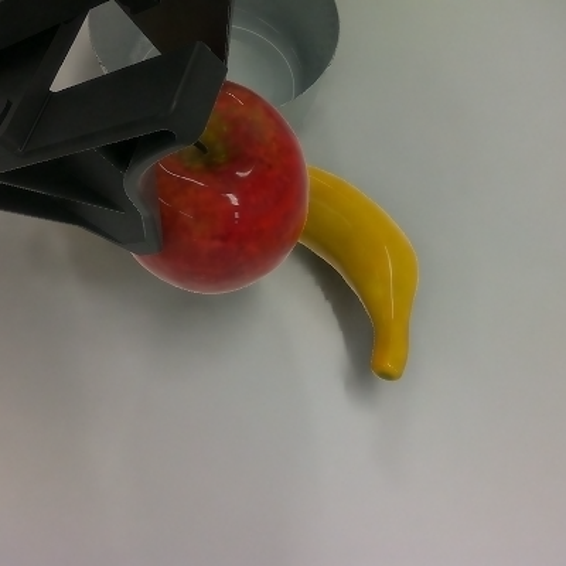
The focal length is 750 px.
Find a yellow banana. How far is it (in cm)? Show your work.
Location: (337, 220)
Edges: (312, 167), (408, 337)
Apparent span = sqrt((408 - 312)**2 + (337 - 167)**2) = 195 px
True span ~ 8.7 cm
Distance from the camera = focal length * true span / apparent span = 750 * 8.7 / 195 = 33.5 cm
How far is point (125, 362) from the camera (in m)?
0.33
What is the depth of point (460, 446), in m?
0.33
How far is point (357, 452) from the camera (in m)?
0.32
